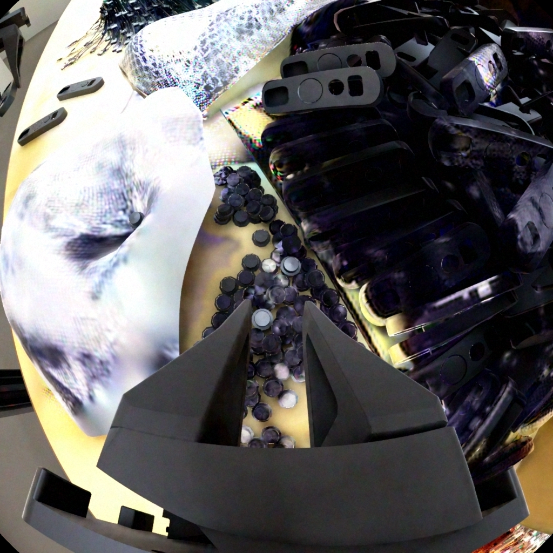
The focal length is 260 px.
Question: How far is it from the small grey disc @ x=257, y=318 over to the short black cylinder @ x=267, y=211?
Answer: 0.071 meters

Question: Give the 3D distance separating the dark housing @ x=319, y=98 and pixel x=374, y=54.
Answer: 0.064 meters

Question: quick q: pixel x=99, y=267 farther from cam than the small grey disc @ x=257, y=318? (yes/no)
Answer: no

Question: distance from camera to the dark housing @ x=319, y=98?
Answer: 0.145 meters

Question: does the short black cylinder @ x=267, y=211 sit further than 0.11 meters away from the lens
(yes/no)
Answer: yes

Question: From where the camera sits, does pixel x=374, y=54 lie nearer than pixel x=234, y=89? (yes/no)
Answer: yes

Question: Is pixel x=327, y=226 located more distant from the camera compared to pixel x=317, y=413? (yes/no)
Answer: yes

